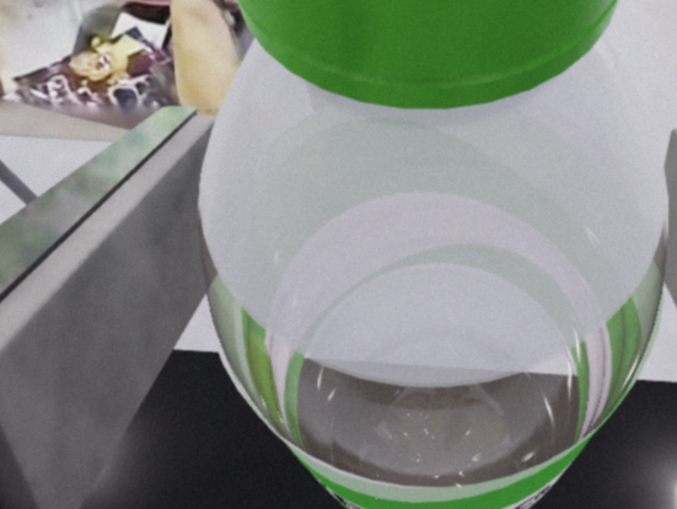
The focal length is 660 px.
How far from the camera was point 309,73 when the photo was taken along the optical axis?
0.046 meters

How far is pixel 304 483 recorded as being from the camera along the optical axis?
0.284 metres

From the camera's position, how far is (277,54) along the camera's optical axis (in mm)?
48

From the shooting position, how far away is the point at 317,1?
4.0 centimetres

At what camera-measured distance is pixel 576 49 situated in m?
0.044

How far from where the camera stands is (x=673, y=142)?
75mm

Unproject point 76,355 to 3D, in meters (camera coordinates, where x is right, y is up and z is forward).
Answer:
(-0.020, -0.008, 0.056)

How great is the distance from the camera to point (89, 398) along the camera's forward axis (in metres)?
0.058

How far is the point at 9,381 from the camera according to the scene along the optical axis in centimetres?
4.8

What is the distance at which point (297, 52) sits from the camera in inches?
1.80
